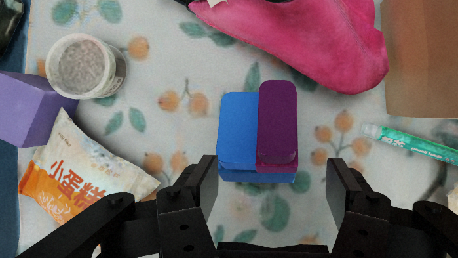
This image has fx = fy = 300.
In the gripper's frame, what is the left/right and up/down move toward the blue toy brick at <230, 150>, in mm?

left 30; down 12

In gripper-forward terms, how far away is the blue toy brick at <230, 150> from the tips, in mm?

69

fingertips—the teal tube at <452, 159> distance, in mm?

207

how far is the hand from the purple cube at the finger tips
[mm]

243

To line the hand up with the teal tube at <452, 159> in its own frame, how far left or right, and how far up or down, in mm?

right 164; down 38

